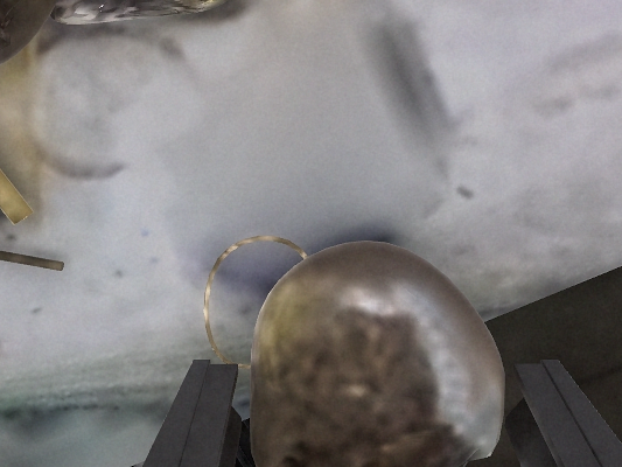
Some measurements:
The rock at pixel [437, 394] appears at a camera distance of 14cm.
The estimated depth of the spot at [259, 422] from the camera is 15cm.
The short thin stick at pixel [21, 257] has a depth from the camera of 18cm.
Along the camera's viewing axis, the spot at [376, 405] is 14cm out.
